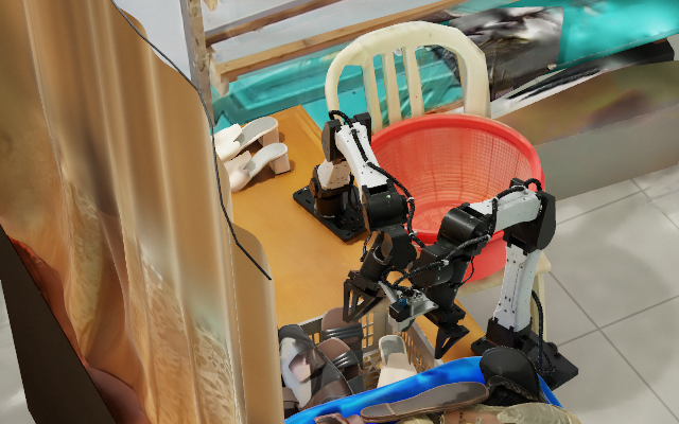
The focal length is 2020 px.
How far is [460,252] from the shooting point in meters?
3.726

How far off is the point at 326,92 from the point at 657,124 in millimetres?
1247

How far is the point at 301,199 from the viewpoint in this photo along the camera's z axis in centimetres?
458.2

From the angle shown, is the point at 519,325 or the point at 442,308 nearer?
the point at 442,308

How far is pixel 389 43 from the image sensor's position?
4899mm

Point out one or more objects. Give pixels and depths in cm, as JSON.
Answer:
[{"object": "cream plastic chair", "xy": [446, 35], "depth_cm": 490.7}, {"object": "upturned sandal", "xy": [411, 405], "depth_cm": 384.0}, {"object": "mule", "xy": [243, 166], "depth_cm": 462.3}, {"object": "red plastic basket", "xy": [526, 171], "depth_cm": 490.1}]

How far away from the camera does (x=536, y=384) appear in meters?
3.850

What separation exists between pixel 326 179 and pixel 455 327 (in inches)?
28.22

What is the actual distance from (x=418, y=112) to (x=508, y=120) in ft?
2.180

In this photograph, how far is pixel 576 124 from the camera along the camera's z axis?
558.9 centimetres

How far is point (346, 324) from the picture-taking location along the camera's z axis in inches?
162.56

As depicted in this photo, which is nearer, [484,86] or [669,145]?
[484,86]

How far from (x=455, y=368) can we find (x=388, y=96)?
1213mm

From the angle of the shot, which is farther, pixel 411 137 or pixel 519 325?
pixel 411 137

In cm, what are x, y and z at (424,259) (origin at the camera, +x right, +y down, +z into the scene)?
(15.6, 8.6, 369.1)

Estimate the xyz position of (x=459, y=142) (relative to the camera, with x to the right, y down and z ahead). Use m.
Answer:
(0.299, -0.172, 5.018)

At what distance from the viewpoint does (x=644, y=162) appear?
18.815 ft

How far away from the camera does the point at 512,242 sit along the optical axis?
13.030ft
